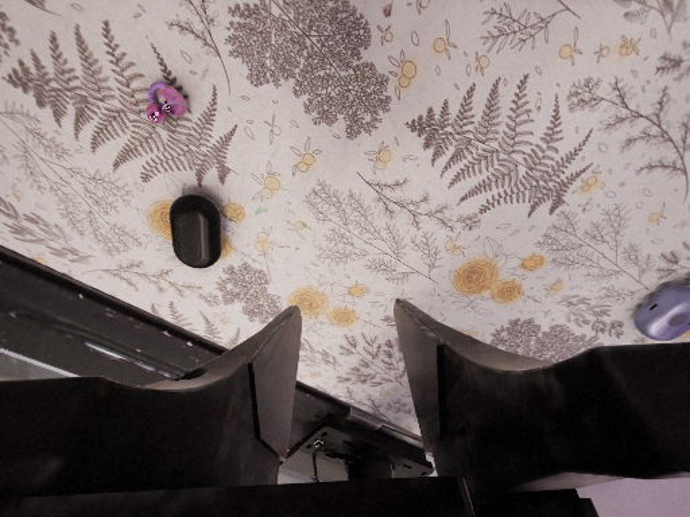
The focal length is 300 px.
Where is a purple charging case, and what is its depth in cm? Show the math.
Position in the image: (670, 311)
Opposite edges: (661, 290), (661, 340)
Size in pixels = 340 - 290 = 50 px
Real size ~ 5.2 cm
Depth = focal length * real size / size in pixels = 300 * 5.2 / 50 = 31.2 cm
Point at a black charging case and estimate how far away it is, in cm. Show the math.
Position in the image: (190, 234)
Opposite edges: (193, 194), (198, 269)
Size in pixels = sqrt((198 - 193)**2 + (269 - 194)**2) = 75 px
Real size ~ 6.6 cm
Depth = focal length * real size / size in pixels = 300 * 6.6 / 75 = 26.4 cm
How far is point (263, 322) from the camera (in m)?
0.328
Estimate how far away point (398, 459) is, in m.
0.428
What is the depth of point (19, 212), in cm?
26.0
